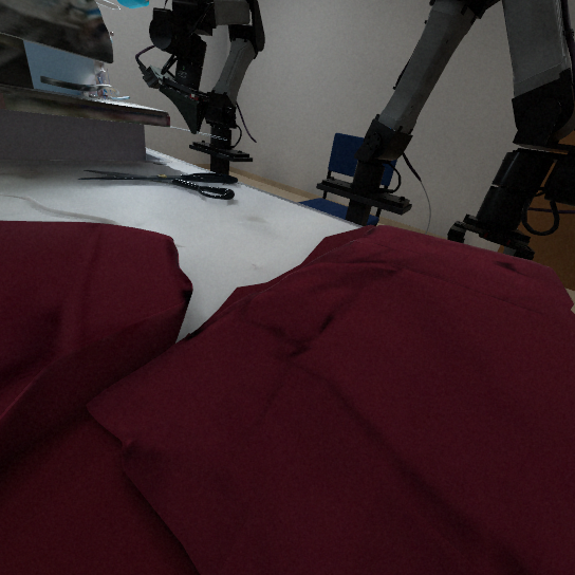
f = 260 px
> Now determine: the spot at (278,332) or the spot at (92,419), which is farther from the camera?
the spot at (278,332)
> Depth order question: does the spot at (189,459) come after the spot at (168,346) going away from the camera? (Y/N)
N
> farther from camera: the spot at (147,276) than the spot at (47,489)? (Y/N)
Y
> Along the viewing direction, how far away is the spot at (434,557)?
about 7.9 cm
